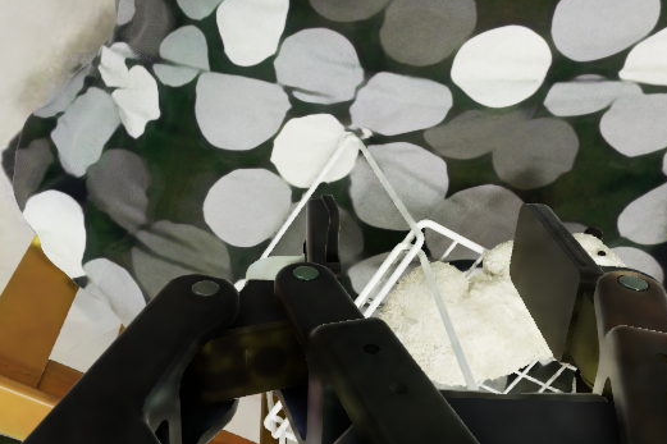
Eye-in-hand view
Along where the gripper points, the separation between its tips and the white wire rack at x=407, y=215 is 32.7 cm.
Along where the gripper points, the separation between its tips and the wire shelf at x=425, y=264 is 28.1 cm.
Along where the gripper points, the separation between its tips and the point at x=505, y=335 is 24.3 cm.
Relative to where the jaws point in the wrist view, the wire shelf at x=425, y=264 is 16.1 cm down.
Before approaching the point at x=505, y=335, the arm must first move 11.4 cm to the right and 19.7 cm down.
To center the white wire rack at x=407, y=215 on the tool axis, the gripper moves 5.4 cm to the right and 14.2 cm down.
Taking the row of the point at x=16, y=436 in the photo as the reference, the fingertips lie above it.
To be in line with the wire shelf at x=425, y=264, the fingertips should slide 6.2 cm to the right.
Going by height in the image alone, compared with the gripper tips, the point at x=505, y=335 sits lower.
